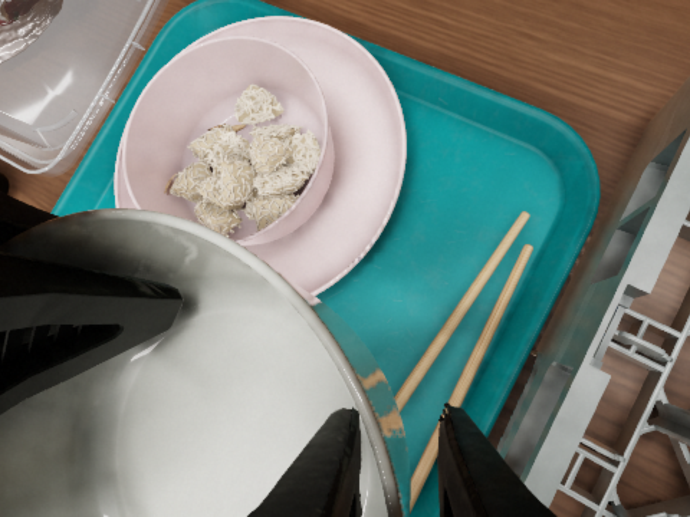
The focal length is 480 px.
Check whether the spot at <539, 460> lies at a greater depth than the wooden chopstick at <503, 302>.
A) Yes B) No
Answer:
B
Which is at a greater distance from the camera, the spot at <505, 239> or the spot at <40, 437>?
A) the spot at <505, 239> B) the spot at <40, 437>
Answer:
A
For this image, determine the depth of the spot at <30, 229>.
A) 3.6 cm B) 10.3 cm C) 6.1 cm D) 17.4 cm
Answer:
B
How far back from the lens is the spot at <273, 75>?
A) 14.0 cm B) 29.2 cm
Answer:
B
Quick one: depth of the spot at <420, 129>?
A) 129.2 cm B) 29.0 cm C) 61.3 cm D) 272.6 cm
Answer:
B
What distance separates the spot at <273, 75> from the wooden chopstick at <503, 302>?
A) 8.6 cm B) 18.8 cm
Answer:
B
Along the viewing direction, how far away is the spot at <268, 447>?
A) 13.0 cm B) 6.9 cm
Answer:
A
